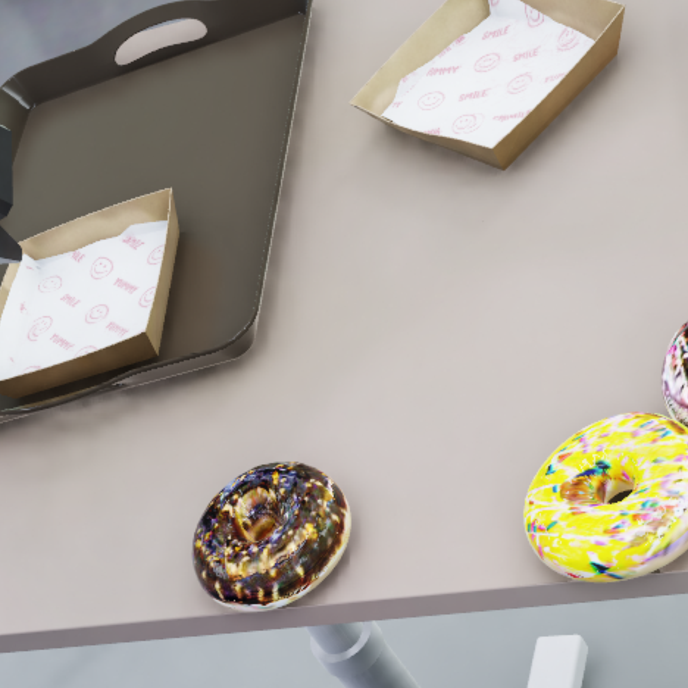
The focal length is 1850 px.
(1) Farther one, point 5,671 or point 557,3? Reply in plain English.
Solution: I think point 5,671.
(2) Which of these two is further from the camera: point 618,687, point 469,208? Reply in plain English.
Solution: Farther: point 618,687
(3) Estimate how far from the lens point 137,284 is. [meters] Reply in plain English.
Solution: Maybe 1.27m.
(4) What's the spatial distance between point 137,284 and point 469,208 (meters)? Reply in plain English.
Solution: I'd say 0.24m.
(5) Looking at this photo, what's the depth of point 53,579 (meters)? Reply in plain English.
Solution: Roughly 1.11m from the viewpoint.
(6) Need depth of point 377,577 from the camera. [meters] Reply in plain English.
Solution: 1.00m.
